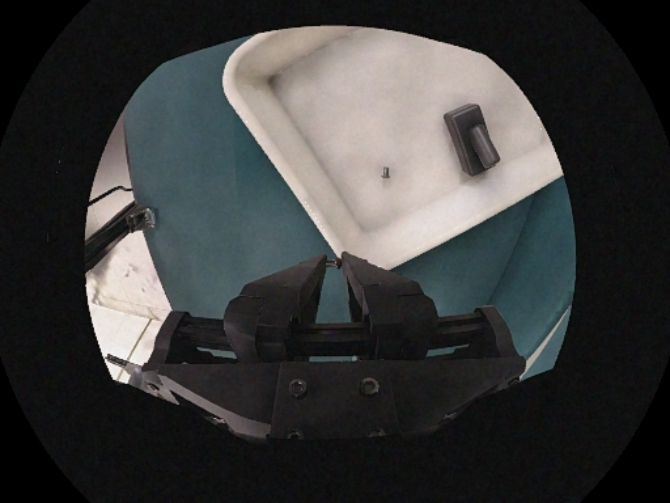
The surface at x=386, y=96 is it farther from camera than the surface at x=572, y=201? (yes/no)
Yes.
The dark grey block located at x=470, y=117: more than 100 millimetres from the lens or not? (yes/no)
Yes.
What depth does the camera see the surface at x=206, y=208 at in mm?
It's about 225 millimetres away.
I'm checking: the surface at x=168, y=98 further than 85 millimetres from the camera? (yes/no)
Yes.
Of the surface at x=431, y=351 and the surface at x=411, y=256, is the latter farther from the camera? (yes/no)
No.
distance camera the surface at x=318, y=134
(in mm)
Close to 192 millimetres.
